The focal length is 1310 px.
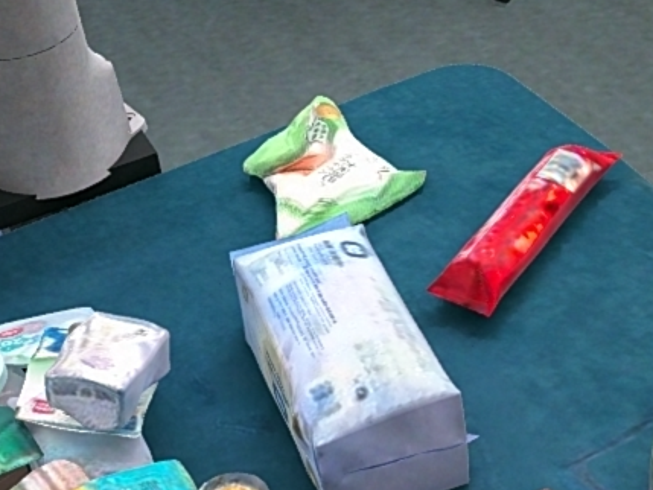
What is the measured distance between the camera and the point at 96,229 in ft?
3.945

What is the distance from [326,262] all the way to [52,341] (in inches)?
8.88

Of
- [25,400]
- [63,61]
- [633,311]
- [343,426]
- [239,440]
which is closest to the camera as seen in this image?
[343,426]

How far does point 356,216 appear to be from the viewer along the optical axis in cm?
115.6

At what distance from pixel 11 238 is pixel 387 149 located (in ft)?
1.188

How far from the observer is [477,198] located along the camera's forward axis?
1.176 meters

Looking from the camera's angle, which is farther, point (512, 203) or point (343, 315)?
point (512, 203)

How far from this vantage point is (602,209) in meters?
1.145

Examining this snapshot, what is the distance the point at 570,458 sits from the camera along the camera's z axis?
3.040 feet

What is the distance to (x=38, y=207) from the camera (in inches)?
48.26

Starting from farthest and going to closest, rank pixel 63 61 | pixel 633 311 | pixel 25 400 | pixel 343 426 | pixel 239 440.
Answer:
pixel 63 61 > pixel 633 311 > pixel 239 440 > pixel 25 400 > pixel 343 426

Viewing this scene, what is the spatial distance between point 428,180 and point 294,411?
384mm

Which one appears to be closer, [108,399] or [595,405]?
[108,399]

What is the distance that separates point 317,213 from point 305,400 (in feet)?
0.979

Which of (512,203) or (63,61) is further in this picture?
(63,61)

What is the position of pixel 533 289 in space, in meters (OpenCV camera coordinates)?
(0.168, 0.037, 1.072)

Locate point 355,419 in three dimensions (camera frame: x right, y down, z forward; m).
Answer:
(0.019, 0.115, 0.859)

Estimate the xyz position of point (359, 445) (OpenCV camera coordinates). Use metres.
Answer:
(0.022, 0.132, 0.863)

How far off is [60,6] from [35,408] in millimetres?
406

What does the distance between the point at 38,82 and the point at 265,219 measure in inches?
9.28

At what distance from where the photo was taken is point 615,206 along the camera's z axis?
1.146m

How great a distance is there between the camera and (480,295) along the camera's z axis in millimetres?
1030

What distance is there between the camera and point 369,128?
1.283 meters
